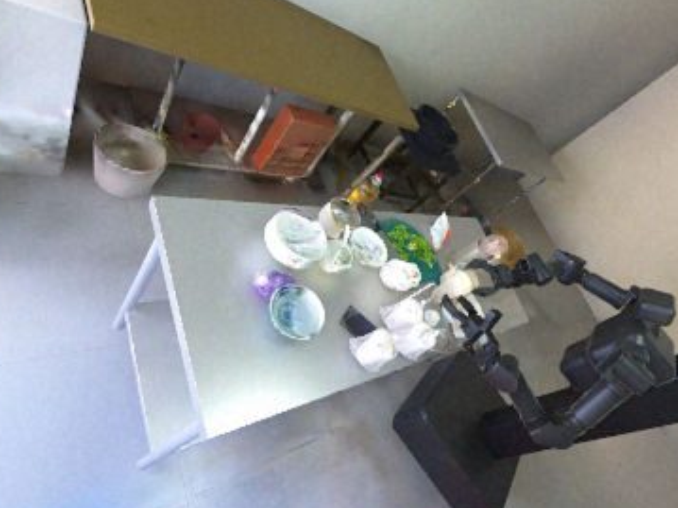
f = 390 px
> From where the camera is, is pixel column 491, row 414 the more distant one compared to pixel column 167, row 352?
Yes.
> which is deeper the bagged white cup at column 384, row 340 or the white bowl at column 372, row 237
The white bowl.
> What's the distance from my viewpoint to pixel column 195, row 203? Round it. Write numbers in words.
One hundred eight centimetres.
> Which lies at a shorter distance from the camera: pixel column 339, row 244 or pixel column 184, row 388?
Pixel column 339, row 244.
